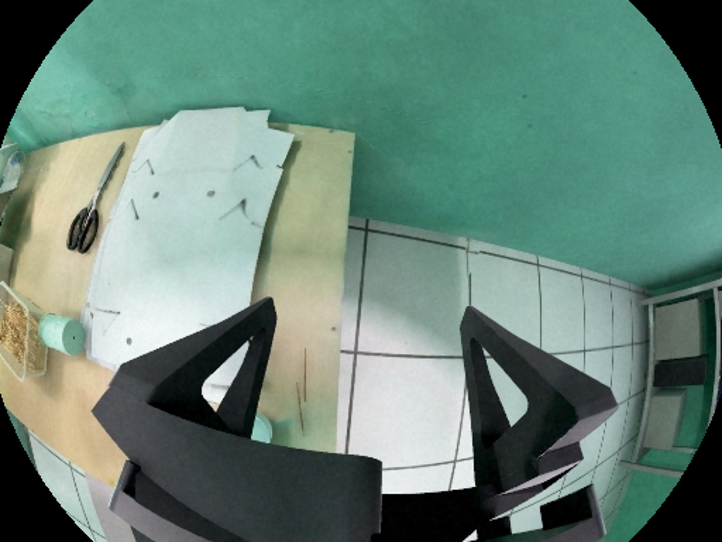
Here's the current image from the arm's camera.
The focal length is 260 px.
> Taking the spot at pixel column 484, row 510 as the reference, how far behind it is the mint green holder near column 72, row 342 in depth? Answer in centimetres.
12 cm
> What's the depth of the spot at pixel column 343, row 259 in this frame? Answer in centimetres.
30 cm
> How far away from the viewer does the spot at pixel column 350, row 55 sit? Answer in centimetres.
23 cm
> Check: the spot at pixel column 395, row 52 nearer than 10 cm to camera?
No
